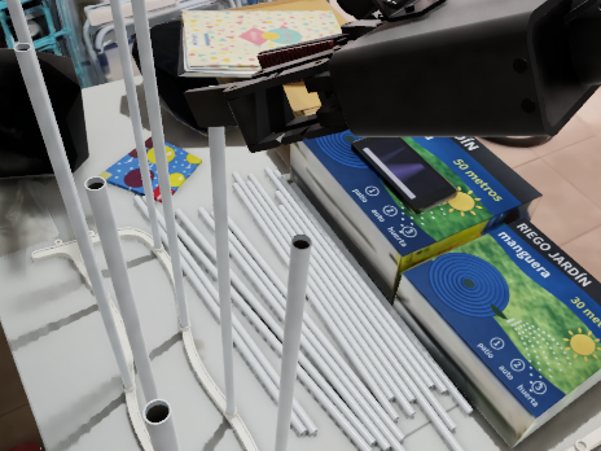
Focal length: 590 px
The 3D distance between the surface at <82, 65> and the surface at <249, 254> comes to 1278 mm.
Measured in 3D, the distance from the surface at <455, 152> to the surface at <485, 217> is 142 mm.
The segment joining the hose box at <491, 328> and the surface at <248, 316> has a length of 340 mm.
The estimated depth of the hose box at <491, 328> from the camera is 762 mm.
